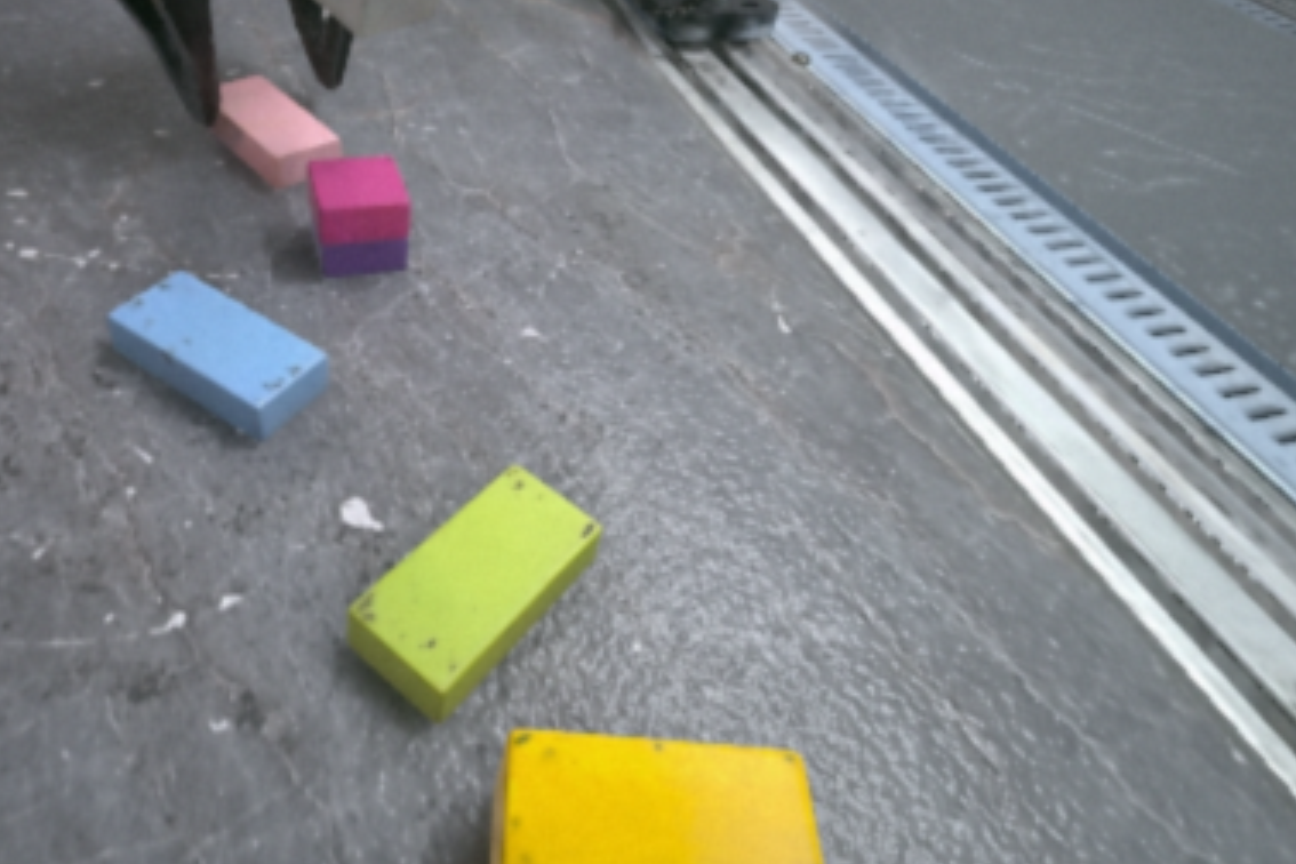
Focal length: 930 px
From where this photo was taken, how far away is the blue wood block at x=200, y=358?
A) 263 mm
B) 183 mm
A) 263 mm
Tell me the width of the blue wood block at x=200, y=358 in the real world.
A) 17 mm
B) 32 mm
B) 32 mm
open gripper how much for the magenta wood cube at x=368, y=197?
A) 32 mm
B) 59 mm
A) 32 mm
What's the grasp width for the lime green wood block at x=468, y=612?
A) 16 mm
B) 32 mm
B) 32 mm
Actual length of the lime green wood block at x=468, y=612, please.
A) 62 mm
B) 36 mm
A) 62 mm
